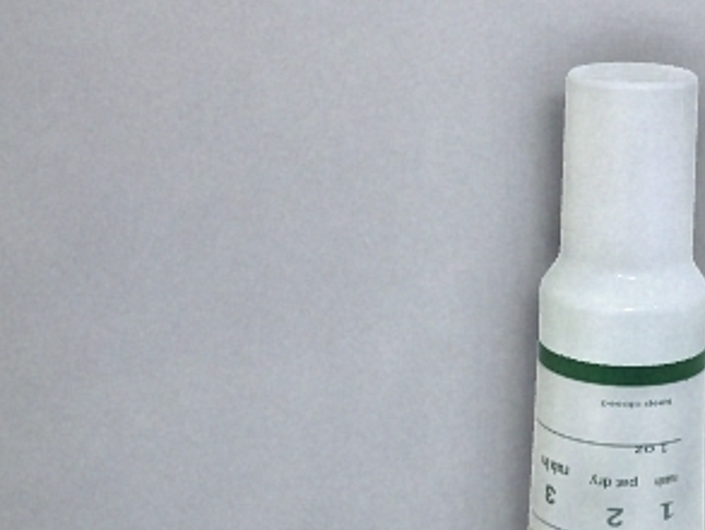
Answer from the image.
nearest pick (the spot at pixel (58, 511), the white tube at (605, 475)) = The white tube at (605, 475)
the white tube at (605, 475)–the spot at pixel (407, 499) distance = 4 cm
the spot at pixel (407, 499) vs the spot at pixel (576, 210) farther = The spot at pixel (407, 499)
